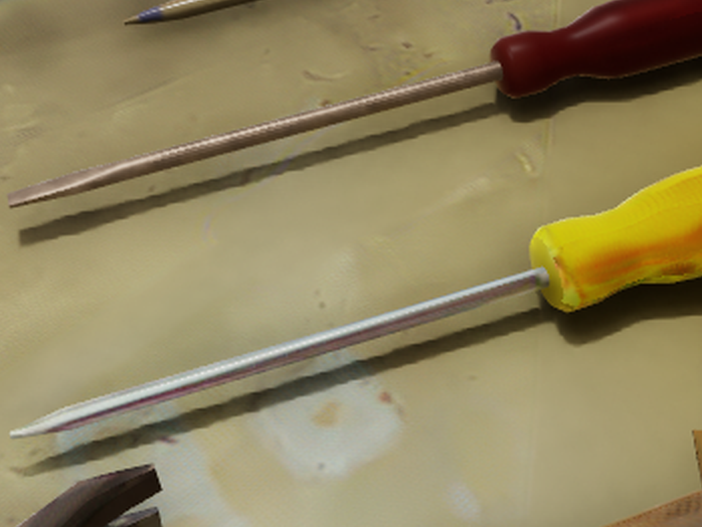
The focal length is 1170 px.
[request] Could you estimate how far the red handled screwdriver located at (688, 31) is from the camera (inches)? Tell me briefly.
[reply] Somewhere near 14 in.
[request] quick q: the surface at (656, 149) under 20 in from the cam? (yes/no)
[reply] Yes
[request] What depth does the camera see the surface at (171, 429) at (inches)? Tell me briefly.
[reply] Approximately 12 in.
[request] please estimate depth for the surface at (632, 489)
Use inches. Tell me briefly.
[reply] About 11 in.
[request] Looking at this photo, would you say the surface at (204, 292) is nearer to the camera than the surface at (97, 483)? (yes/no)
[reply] No
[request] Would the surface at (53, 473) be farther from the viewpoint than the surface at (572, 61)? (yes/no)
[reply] No
